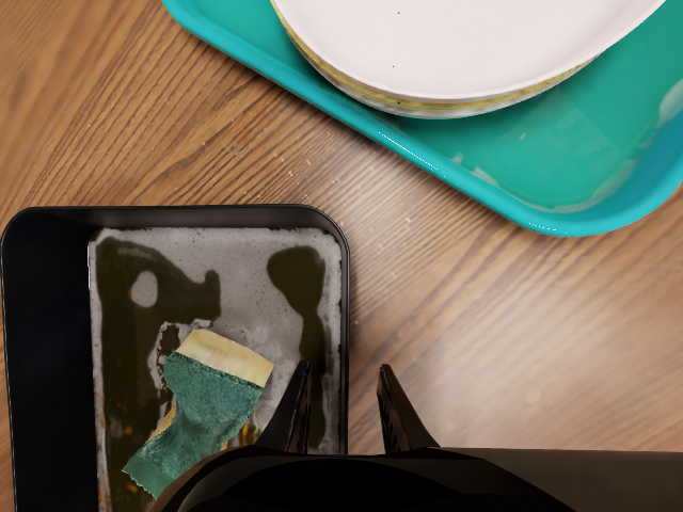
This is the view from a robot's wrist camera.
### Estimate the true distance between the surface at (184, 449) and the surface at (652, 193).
Around 27.2cm, point to point.

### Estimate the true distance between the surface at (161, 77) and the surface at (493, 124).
Around 20.5cm, point to point.

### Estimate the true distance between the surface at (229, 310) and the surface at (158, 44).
Around 17.7cm, point to point.

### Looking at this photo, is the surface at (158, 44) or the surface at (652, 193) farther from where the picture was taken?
The surface at (158, 44) is deeper.

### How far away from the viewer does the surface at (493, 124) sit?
Roughly 13.5cm.

